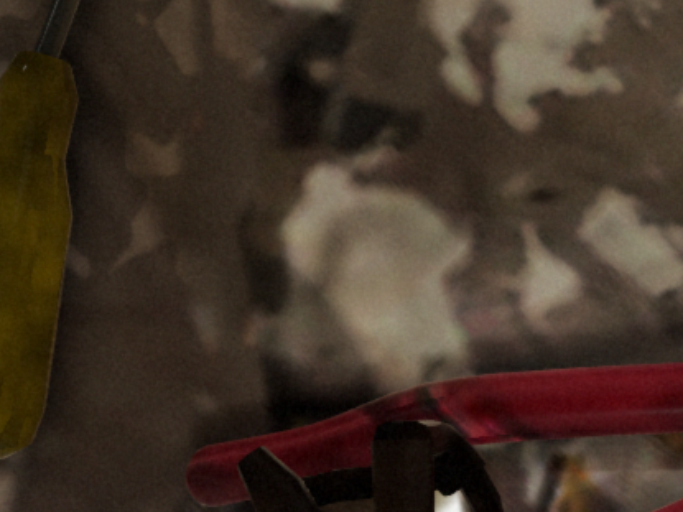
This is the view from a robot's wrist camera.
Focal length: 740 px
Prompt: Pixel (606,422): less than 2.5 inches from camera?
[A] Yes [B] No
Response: [B]

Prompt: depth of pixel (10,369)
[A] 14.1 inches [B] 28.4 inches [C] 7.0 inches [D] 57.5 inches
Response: [C]

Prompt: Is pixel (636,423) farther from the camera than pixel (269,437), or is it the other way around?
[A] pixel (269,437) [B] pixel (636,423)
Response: [A]

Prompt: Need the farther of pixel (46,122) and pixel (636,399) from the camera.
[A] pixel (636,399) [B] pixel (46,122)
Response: [B]

